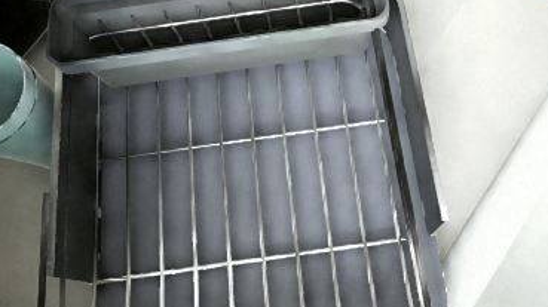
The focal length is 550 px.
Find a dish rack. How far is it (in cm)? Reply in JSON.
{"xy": [274, 238], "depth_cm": 49.8}
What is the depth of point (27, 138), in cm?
46.1
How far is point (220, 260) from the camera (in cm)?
49.4
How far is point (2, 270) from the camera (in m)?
0.535
